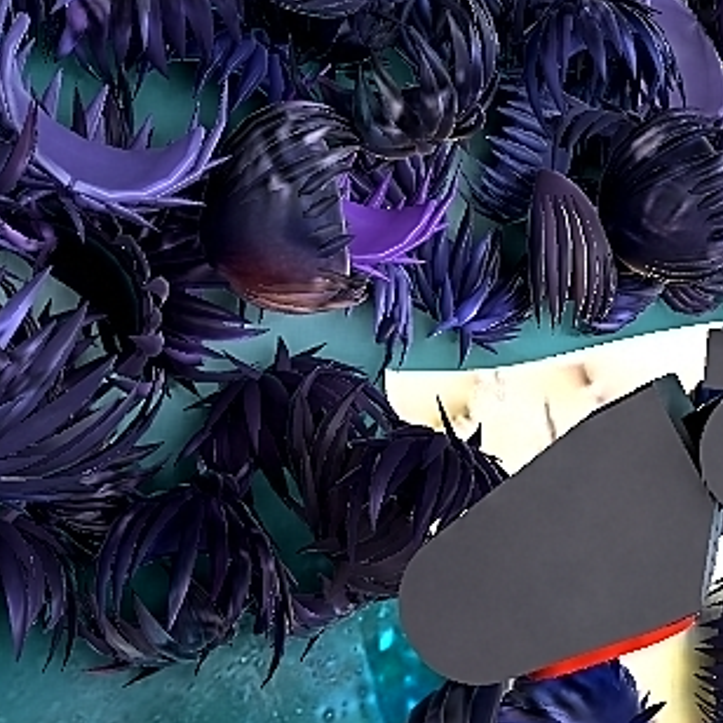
Operator: Which is the more distant of the surface at (543,517) and the surface at (350,609)?
A) the surface at (350,609) B) the surface at (543,517)
Robot: A
Operator: how far apart the surface at (350,609) and the surface at (670,5)
A) 6.0 in B) 9.5 in
Robot: B
Operator: quick q: the surface at (235,606) farther from cam than the surface at (670,5)?
A) No B) Yes
Robot: A
Operator: Looking at this photo, what's the depth of the surface at (576,710)?
A) 34.2 in B) 15.9 in C) 7.4 in
Robot: B
Operator: Length of the straight line joining the surface at (29,167) and the surface at (543,517)?
A) 8.8 in B) 6.2 in
Robot: B
Operator: What's the 3D distance the surface at (360,235) to the surface at (576,710)?
A) 3.7 in B) 6.4 in C) 2.1 in
Robot: B
Operator: Check whether the surface at (360,235) lies at a greater depth than the surface at (29,167).
A) No B) Yes
Robot: B
